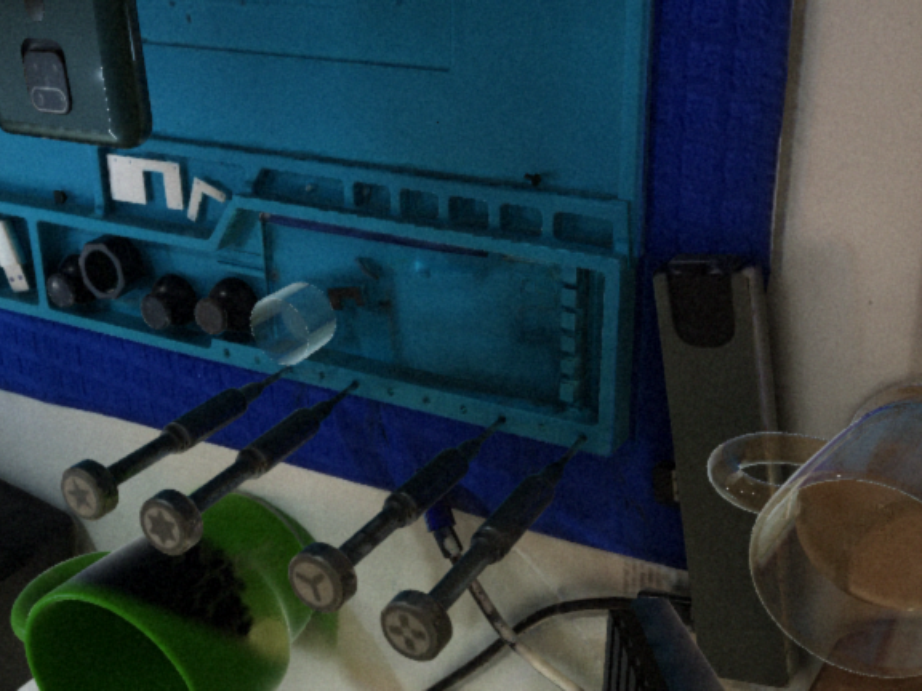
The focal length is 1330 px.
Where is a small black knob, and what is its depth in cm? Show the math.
Location: (224, 299)
Edge pixels: (227, 277), (227, 331)
Apparent size = 331 - 277 = 54 px
Actual size ≈ 2.1 cm
Distance = focal length · actual size / apparent size = 1330 · 2.1 / 54 = 51.7 cm
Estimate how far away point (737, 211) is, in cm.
40.2
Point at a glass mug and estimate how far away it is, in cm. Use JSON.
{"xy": [877, 514], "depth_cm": 36.5}
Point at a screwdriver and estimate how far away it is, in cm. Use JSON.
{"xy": [413, 634], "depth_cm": 36.5}
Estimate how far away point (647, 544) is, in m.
0.464
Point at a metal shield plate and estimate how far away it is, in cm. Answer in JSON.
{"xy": [127, 189], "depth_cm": 53.8}
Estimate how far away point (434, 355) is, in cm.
48.5
